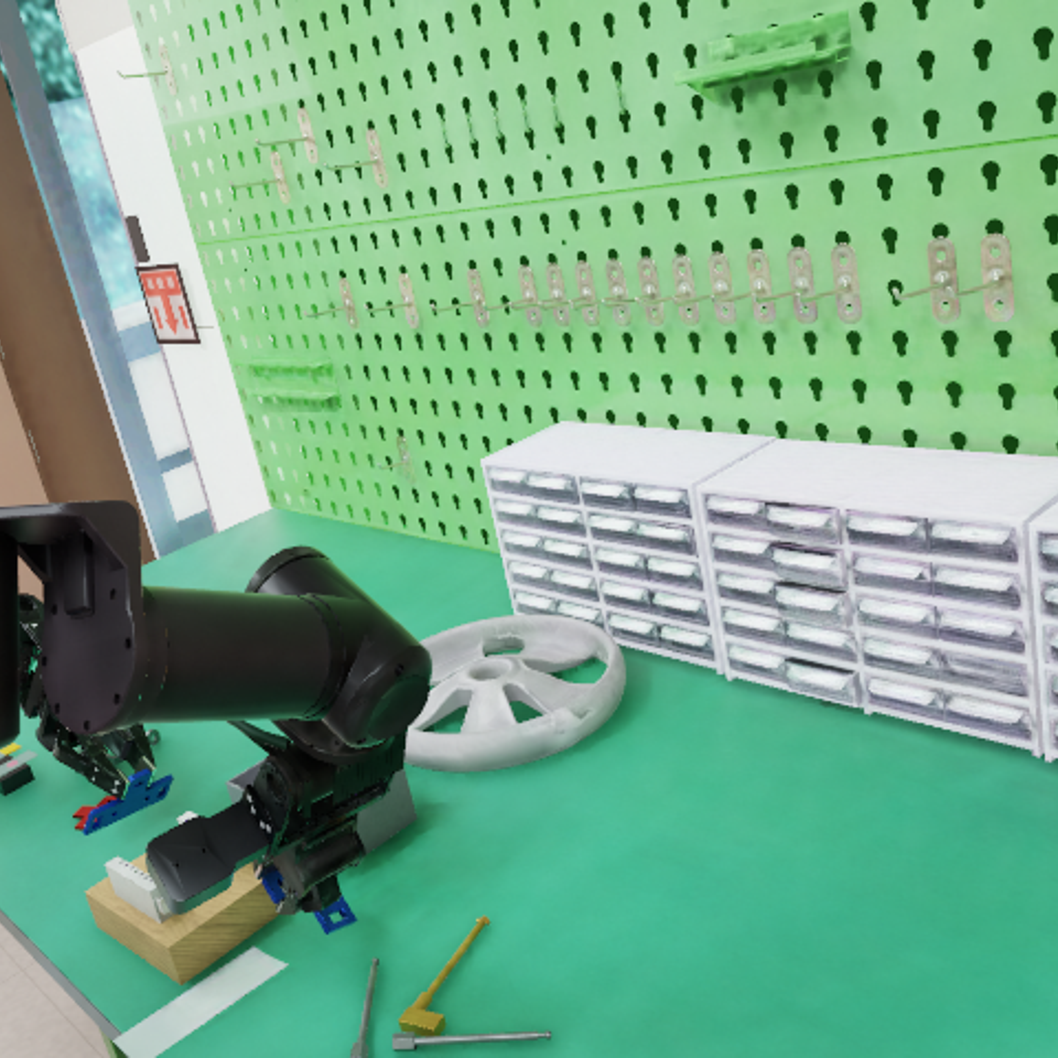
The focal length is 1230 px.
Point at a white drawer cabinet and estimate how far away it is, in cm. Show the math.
Pixel: (869, 552)
Endpoints: (703, 533), (1033, 601)
Apparent span = sqrt((1033 - 703)**2 + (601 - 533)**2) = 337 px
True span ~ 32.7 cm
Depth = focal length * true span / apparent span = 1230 * 32.7 / 337 = 119.4 cm
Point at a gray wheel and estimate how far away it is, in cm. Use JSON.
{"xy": [486, 719], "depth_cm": 131.5}
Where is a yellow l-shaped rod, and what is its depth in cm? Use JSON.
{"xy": [428, 1023], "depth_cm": 92.3}
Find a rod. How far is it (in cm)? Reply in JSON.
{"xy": [404, 1039], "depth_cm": 91.1}
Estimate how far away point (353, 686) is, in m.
0.727
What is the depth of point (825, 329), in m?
1.254
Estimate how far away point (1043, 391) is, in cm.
110.4
